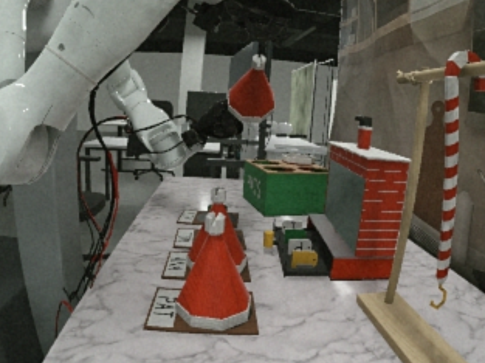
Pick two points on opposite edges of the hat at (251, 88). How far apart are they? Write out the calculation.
Real size ≈ 8.6 cm
Edges: (232, 88), (271, 88)
Size in the image = 271 - 232 = 39 px
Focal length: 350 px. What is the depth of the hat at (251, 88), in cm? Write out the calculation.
Distance from the camera = focal length × real size / size in the image = 350 × 8.6 / 39 = 77.2 cm
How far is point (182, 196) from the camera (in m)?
1.12
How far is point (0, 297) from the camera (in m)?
0.52
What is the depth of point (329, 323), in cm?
47.5
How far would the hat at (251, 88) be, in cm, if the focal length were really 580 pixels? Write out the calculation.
Distance from the camera = focal length × real size / size in the image = 580 × 8.6 / 39 = 127.9 cm
